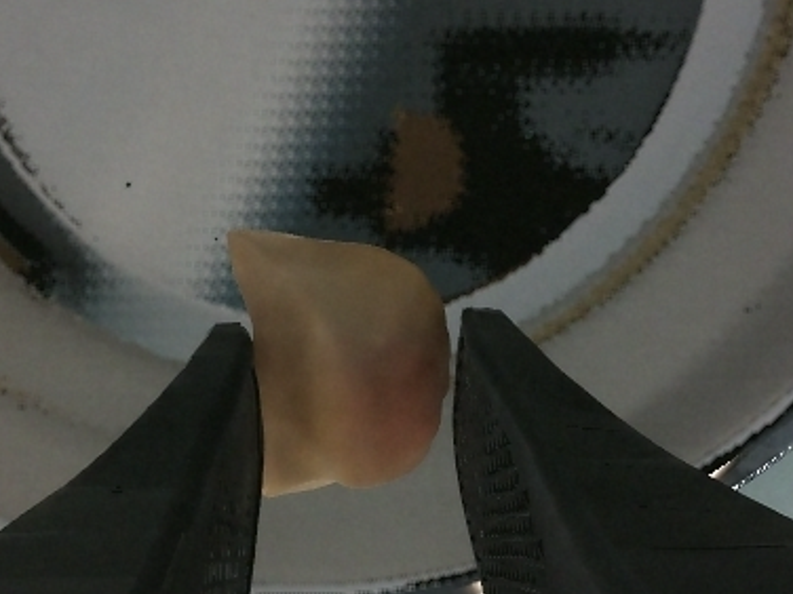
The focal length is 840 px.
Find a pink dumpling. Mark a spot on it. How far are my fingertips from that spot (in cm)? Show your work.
Where the fingertips would meet: pixel (350, 373), depth ≈ 11.9 cm
Pink dumpling: pixel (353, 333), depth ≈ 10.1 cm
Ahead = object depth - fingertip depth = 10.1 - 11.9 = -1.8 cm
Right of the fingertips ≈ 0.0 cm
Down from the fingertips ≈ -0.6 cm
Total distance = √(ahead² + right² + down²) = √((-1.8)² + 0.0² + (-0.6)²) = 1.9 cm
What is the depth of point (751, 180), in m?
0.185
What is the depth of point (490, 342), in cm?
10.0
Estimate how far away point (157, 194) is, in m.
0.226
